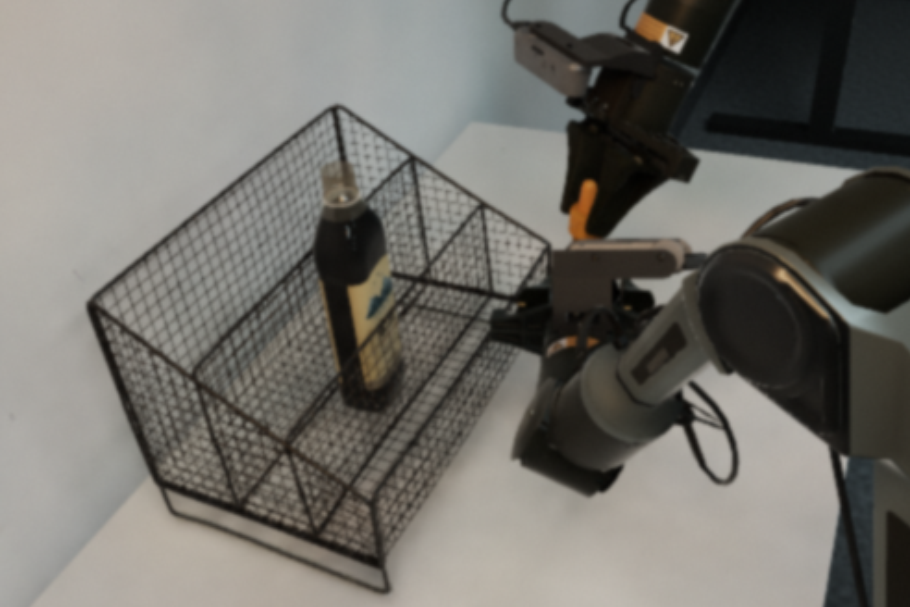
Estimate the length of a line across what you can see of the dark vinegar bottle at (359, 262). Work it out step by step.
Real size ≈ 6.4 cm
Opposite edges: (316, 269), (388, 259)
Size in pixels = √((388 - 316)² + (269 - 259)²) = 73 px
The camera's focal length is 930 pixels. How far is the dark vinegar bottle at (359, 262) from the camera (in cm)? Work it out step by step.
Distance = focal length × real size / size in pixels = 930 × 6.4 / 73 = 81.5 cm
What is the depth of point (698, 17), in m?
0.66
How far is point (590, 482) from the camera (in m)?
0.57
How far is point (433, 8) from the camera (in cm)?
122.4
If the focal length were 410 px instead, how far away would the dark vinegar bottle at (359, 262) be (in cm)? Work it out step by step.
Distance = focal length × real size / size in pixels = 410 × 6.4 / 73 = 35.9 cm
